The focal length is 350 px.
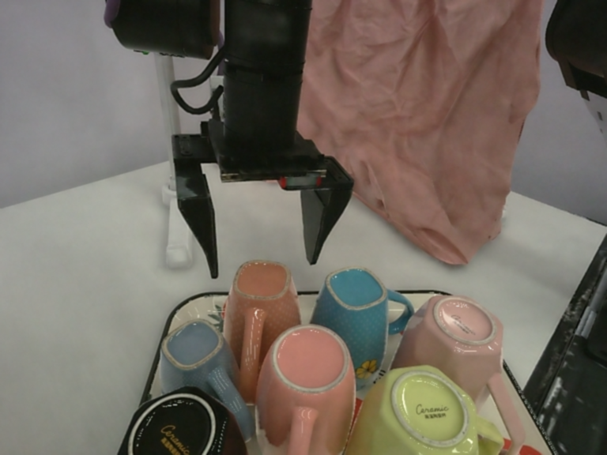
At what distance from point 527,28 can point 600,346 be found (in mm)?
385

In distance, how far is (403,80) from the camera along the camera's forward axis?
53.6cm

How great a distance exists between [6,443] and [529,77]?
685 millimetres

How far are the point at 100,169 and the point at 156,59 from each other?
30.4 cm

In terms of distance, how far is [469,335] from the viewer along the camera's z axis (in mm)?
265

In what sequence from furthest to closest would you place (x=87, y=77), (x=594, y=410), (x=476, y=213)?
1. (x=87, y=77)
2. (x=476, y=213)
3. (x=594, y=410)

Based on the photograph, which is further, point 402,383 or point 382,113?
point 382,113

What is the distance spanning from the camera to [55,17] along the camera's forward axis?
1.726ft

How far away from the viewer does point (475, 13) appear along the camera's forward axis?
0.432 metres

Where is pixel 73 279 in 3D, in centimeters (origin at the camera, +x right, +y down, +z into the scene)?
(-29.4, 6.6, 44.5)

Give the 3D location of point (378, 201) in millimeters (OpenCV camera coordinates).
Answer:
(126, -43, 584)

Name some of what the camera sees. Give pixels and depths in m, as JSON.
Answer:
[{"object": "coral pink mug", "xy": [311, 370], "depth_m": 0.244}]

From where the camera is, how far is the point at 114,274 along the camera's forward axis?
1.494ft

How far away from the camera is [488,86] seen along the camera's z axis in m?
0.499

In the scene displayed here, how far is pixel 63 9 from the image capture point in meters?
0.528

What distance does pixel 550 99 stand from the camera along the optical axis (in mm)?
657

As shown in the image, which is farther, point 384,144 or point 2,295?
point 384,144

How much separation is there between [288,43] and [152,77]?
1.803 feet
